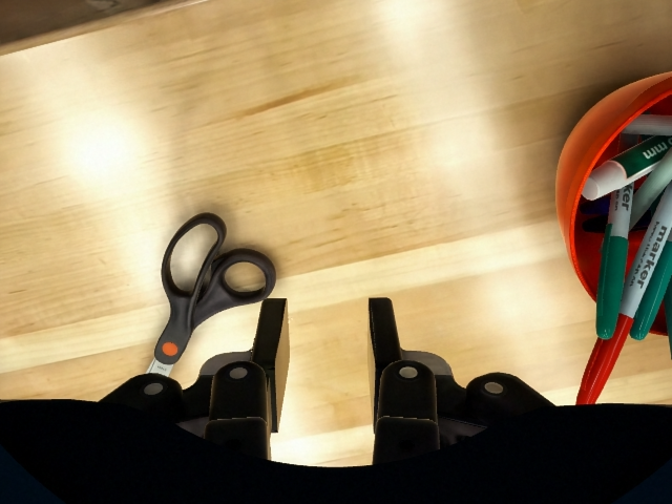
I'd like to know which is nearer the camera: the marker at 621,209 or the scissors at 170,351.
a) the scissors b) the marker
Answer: b
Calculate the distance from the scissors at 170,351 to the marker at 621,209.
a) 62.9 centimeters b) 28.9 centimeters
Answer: b
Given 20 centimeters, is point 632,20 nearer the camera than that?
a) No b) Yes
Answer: a
